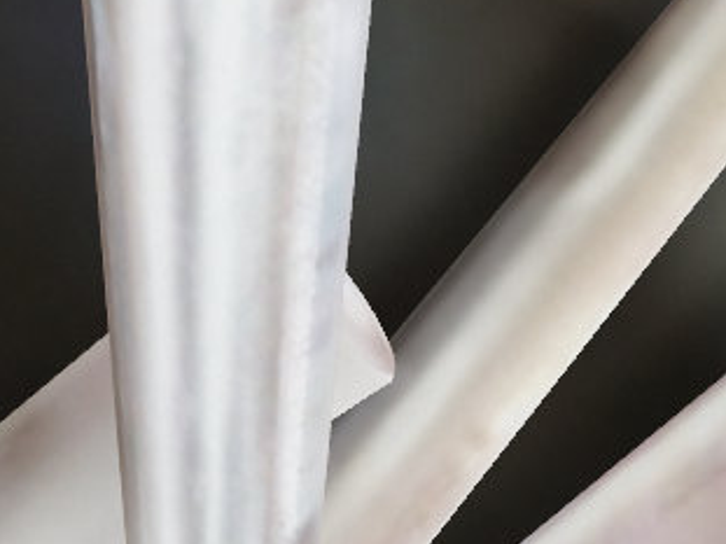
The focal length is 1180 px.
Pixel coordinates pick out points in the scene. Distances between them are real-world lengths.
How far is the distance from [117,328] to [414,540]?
0.172 ft

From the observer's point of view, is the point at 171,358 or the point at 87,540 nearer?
the point at 171,358

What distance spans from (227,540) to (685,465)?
0.061 metres

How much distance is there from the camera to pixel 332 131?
89 millimetres

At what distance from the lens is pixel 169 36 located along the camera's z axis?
82mm

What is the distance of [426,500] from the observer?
0.132 m

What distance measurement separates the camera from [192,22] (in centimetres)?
8.1

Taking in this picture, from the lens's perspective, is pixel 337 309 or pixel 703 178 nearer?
pixel 337 309

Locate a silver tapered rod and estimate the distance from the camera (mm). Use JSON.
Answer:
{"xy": [241, 194], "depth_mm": 87}

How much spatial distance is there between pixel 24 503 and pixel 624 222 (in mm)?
70

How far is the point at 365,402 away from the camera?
5.25 inches

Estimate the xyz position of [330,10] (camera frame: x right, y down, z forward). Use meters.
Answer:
(-0.002, -0.019, 0.084)

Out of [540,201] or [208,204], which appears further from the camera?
[540,201]

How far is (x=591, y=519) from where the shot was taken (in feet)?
0.472

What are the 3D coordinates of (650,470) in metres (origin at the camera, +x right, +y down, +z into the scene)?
(0.033, 0.023, 0.142)

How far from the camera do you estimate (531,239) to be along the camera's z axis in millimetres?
126

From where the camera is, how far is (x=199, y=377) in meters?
0.095
